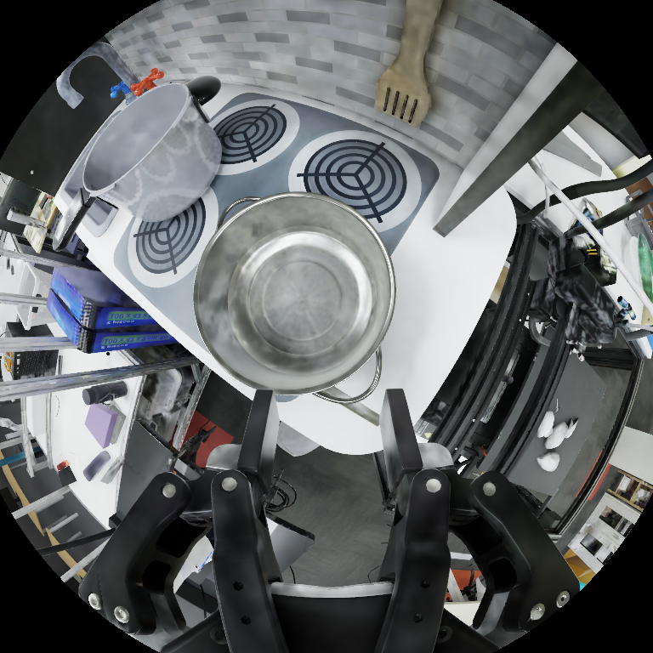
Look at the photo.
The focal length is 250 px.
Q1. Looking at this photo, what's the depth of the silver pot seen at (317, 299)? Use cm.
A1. 19.0

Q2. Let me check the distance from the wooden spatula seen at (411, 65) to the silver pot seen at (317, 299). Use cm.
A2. 19.7

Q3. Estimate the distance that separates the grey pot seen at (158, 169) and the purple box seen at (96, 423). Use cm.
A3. 136.1

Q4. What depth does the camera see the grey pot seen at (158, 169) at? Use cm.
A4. 13.1

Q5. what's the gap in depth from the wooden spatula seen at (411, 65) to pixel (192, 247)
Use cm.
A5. 9.6

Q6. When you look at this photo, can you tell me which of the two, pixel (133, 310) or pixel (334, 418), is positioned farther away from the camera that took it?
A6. pixel (133, 310)

